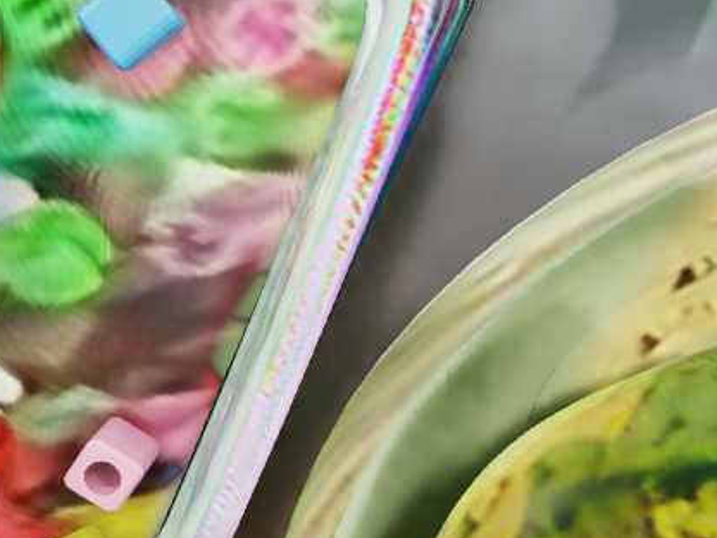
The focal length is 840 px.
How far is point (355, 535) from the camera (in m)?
0.171
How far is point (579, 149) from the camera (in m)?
0.194
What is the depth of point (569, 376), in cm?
20.5
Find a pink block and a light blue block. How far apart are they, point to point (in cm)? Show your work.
Pink block: at (121, 468), depth: about 14.2 cm
Light blue block: at (143, 26), depth: about 12.4 cm
Offset in the image plane: about 6.9 cm
Depth offset = 14.2 - 12.4 = 1.8 cm
Straight-line distance = sqrt(offset in the image plane^2 + depth offset^2) = sqrt(6.9^2 + 1.8^2) = 7.1 cm
